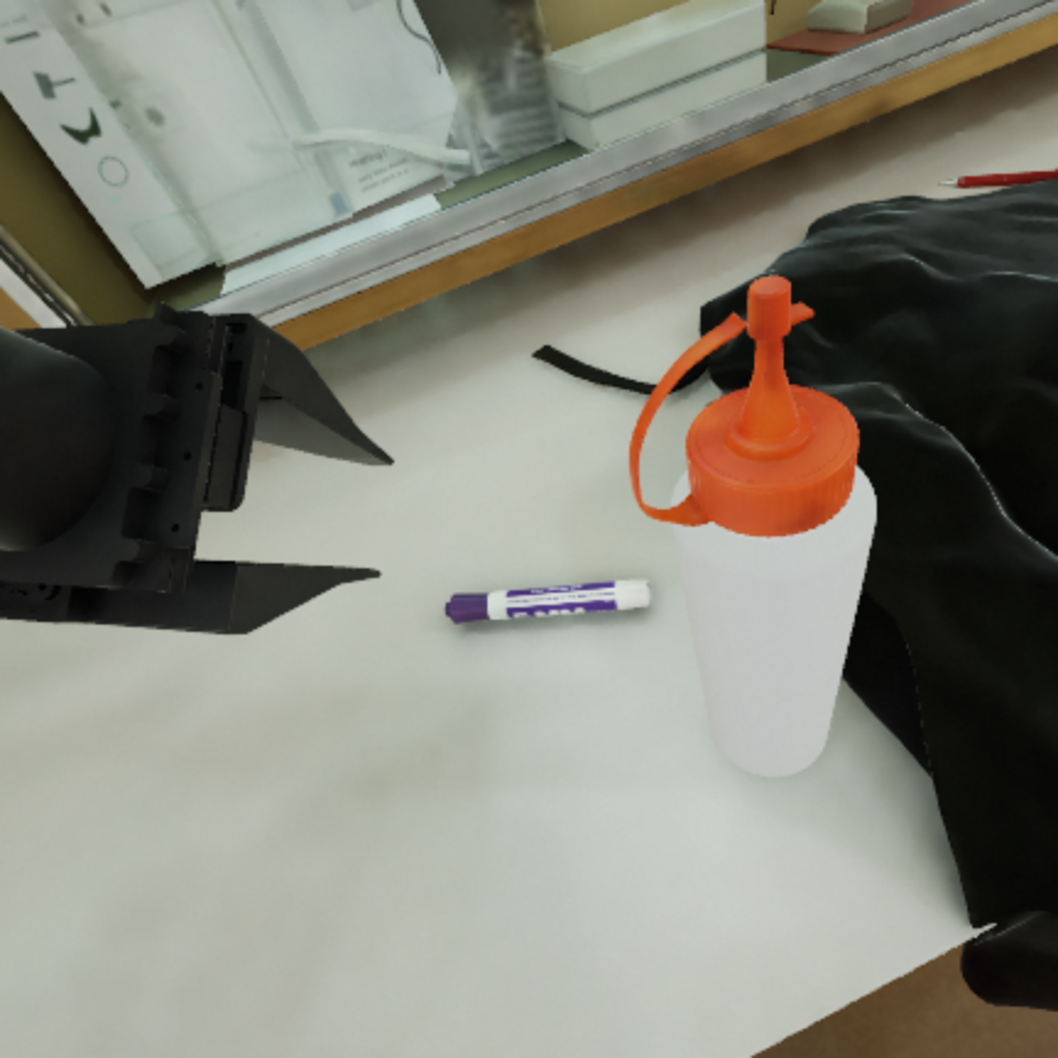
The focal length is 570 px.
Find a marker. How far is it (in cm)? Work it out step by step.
Position in the image: (579, 596)
Endpoints: (487, 607), (651, 592)
Apparent size = sqrt((651 - 487)^2 + (607 - 592)^2) = 165 px
Actual size: about 9.4 cm
Distance = focal length * actual size / apparent size = 570 * 9.4 / 165 = 32.5 cm
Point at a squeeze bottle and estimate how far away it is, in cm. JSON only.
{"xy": [797, 623], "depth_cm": 15.5}
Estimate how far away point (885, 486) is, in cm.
25.4
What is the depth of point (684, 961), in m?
0.217
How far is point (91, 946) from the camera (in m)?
0.271
